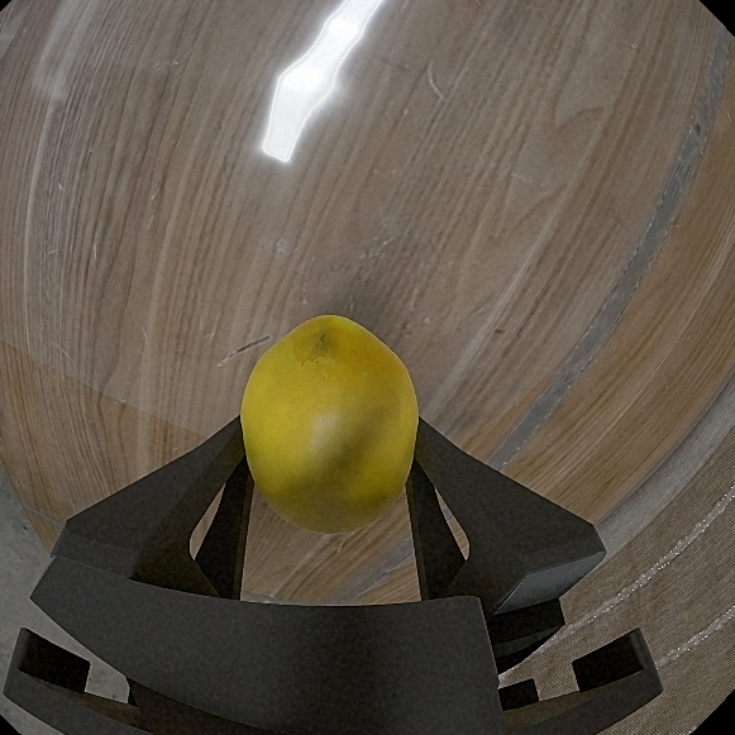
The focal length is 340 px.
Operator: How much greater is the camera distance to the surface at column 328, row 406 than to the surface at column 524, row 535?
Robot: 3 cm
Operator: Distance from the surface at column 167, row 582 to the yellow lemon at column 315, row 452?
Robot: 5 cm
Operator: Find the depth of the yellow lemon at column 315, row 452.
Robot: 8 cm
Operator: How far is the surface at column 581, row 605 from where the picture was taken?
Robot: 32 cm
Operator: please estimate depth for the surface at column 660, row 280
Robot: 17 cm
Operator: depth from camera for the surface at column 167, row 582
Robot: 5 cm
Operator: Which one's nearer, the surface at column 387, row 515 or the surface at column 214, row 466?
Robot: the surface at column 214, row 466
